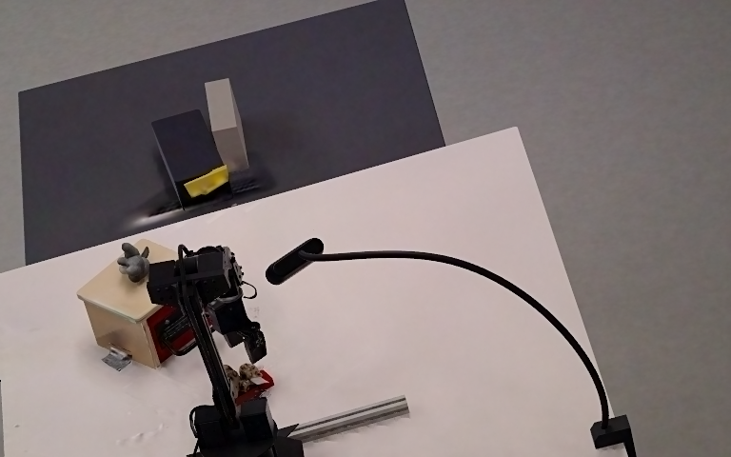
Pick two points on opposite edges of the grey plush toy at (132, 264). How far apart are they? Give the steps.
True size ~ 5.0 cm
Opposite edges: (130, 279), (136, 248)
Size in pixels = sqrt((136 - 130)**2 + (279 - 248)**2) = 32 px
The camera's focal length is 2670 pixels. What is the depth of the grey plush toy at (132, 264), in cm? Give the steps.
Depth = focal length * true size / size in pixels = 2670 * 5.0 / 32 = 417.2 cm
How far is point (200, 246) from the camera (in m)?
4.328
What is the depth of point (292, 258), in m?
3.621
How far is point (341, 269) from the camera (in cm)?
419.4
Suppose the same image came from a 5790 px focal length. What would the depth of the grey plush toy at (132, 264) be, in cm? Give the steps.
Depth = focal length * true size / size in pixels = 5790 * 5.0 / 32 = 904.7 cm
